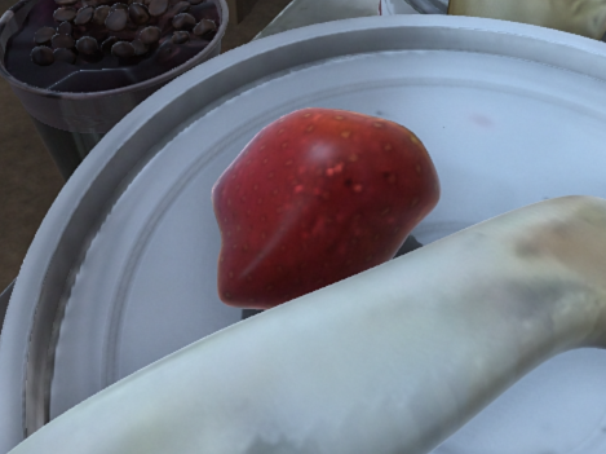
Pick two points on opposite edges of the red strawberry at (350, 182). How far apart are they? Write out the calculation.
Physical size ≈ 4.0 cm
Edges: (220, 234), (427, 152)
Apparent size = √((427 - 220)² + (234 - 152)²) = 223 px
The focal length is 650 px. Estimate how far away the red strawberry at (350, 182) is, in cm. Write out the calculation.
Depth = focal length · physical size / apparent size = 650 · 4.0 / 223 = 11.7 cm
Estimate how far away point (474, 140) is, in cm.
15.7
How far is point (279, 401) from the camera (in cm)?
8.9
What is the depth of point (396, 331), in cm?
9.8
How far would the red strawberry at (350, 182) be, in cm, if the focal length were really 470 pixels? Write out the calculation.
Depth = focal length · physical size / apparent size = 470 · 4.0 / 223 = 8.4 cm
